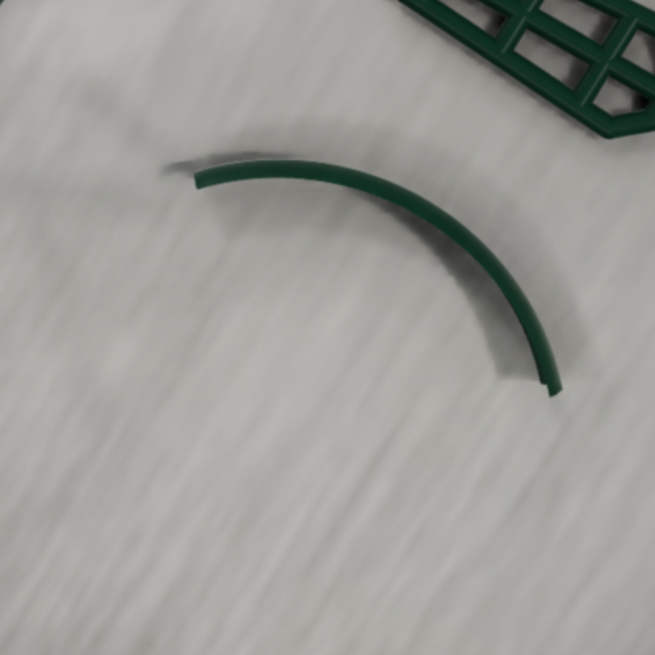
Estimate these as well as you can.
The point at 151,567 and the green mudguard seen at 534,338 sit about 2.4 in from each other.
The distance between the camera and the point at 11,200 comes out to 7.3 in.
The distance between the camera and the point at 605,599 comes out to 7.6 in.
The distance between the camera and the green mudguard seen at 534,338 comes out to 7.1 in.
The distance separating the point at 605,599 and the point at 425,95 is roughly 2.8 in.
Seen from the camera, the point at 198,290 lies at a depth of 7.4 in.
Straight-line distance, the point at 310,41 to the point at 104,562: 3.0 in.
